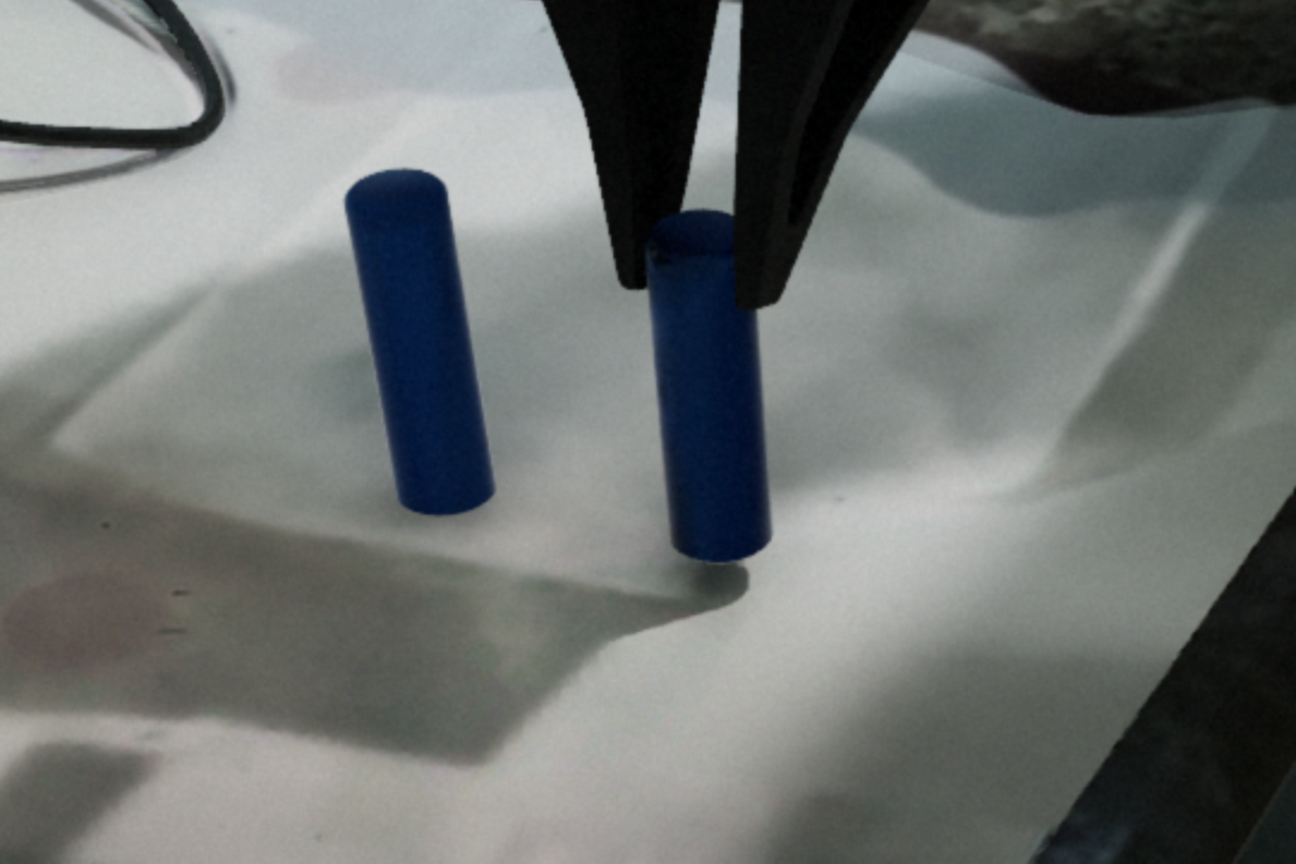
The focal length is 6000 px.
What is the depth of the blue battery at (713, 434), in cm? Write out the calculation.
True size ≈ 6.4 cm
Edge pixels: (695, 208), (724, 561)
Apparent size = √((724 - 695)² + (561 - 208)²) = 354 px
Distance = focal length · true size / apparent size = 6000 · 6.4 / 354 = 108.5 cm
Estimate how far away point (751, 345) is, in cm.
102.9
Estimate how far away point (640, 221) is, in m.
1.020
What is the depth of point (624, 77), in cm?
100.5
